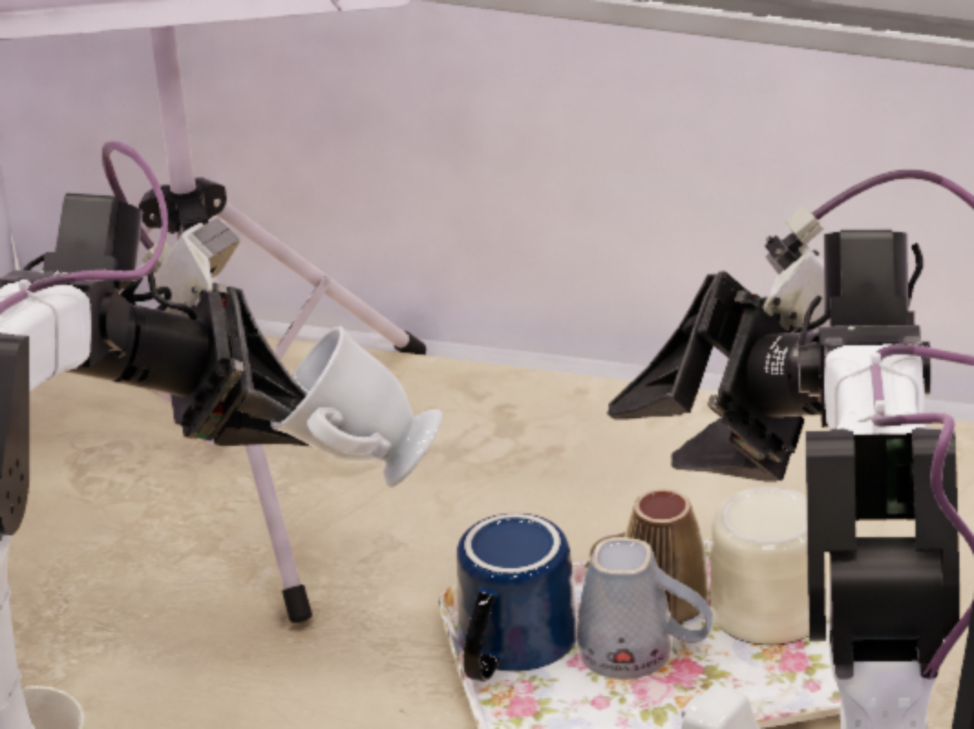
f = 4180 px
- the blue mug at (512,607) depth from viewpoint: 3.03 m.
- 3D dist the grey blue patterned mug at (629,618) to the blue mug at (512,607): 0.09 m.
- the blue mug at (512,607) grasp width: 0.09 m.
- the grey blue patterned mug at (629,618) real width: 0.09 m.
